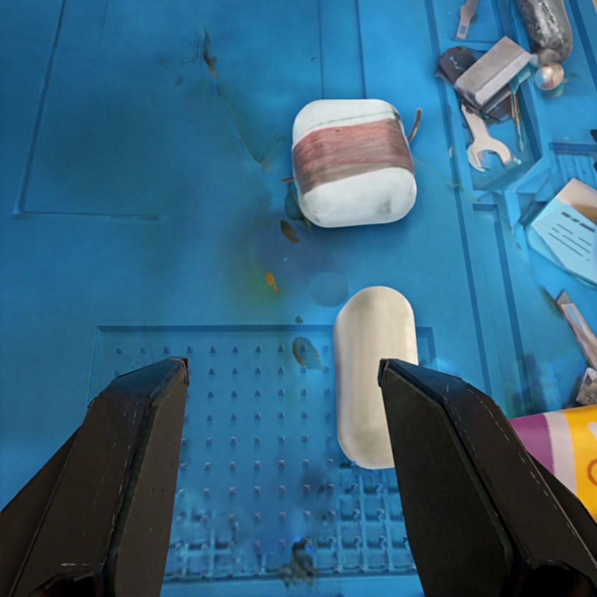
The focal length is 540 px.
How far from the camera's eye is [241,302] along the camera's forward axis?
0.193 metres

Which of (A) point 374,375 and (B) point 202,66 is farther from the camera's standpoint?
(B) point 202,66

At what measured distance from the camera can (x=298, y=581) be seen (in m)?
0.158

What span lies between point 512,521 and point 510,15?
0.274 metres

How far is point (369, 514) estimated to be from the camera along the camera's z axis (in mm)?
174

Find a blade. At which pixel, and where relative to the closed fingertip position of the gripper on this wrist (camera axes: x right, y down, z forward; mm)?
[467, 11], offset (85, -153, 161)

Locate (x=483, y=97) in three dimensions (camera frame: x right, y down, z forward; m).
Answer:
(0.079, -0.086, 0.234)

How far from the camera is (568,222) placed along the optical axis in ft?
0.722

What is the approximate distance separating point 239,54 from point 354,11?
6.2 centimetres

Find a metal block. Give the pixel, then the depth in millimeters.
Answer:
[480,79], 237 millimeters

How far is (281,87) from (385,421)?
0.503ft

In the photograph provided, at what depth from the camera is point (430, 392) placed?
0.079m

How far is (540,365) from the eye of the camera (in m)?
0.197

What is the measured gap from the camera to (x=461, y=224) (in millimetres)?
214

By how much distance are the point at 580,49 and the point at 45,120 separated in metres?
0.249

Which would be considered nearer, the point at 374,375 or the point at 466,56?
the point at 374,375

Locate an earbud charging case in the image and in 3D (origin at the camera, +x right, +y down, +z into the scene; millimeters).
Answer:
[336,145], at (14, -56, 199)

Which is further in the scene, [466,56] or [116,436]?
[466,56]

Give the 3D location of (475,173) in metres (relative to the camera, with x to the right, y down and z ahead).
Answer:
(0.074, -0.052, 0.228)

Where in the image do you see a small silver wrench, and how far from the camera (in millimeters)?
[472, 116], 239 millimeters

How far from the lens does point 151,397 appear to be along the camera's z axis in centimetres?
7.2
